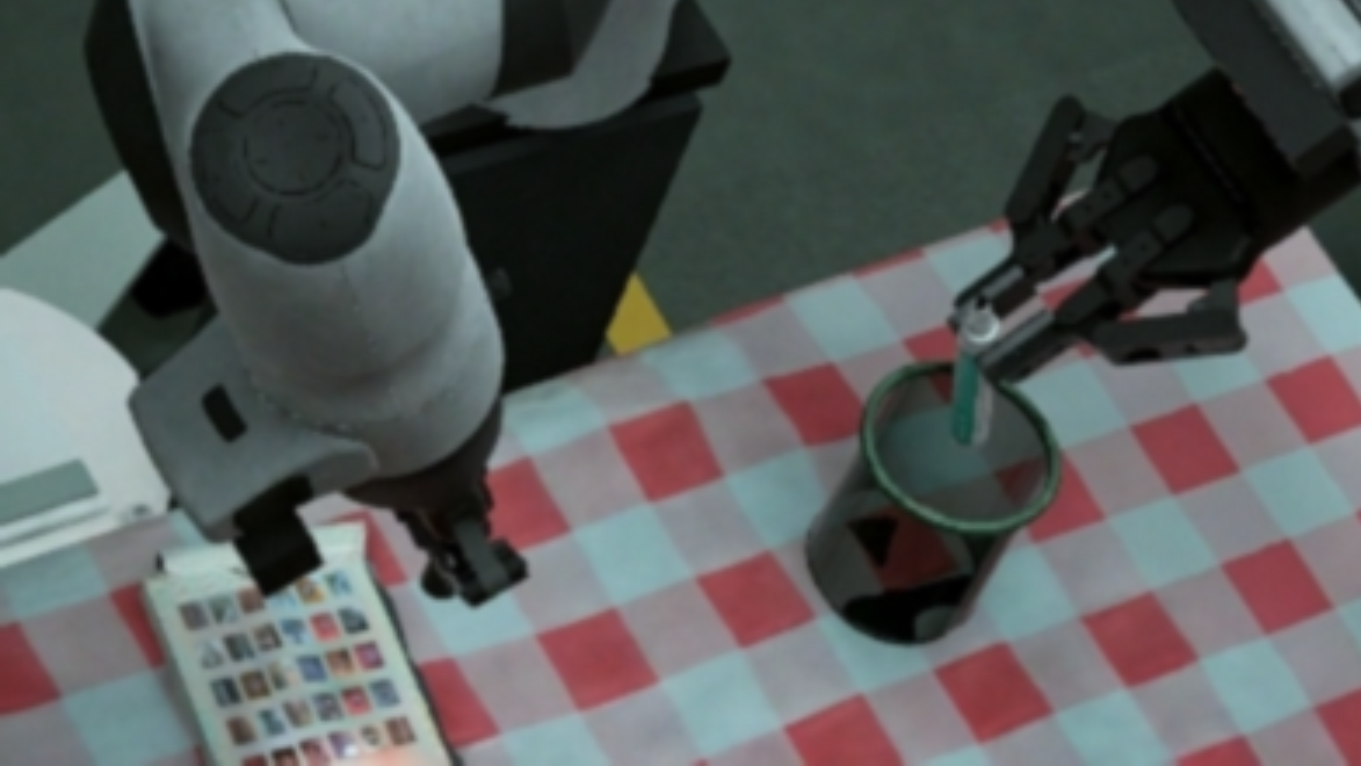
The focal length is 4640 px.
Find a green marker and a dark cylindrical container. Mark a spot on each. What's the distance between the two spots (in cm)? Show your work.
Green marker: at (976, 423), depth ≈ 195.2 cm
Dark cylindrical container: at (885, 548), depth ≈ 199.4 cm
Difference in the image plane ≈ 6.7 cm
Depth difference = 199.4 − 195.2 = 4.2 cm
Total distance = √(difference in the image plane² + depth difference²) = √(6.7² + 4.2²) = 7.9 cm
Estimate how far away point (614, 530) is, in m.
2.030
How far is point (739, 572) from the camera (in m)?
2.037
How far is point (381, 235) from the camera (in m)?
1.515
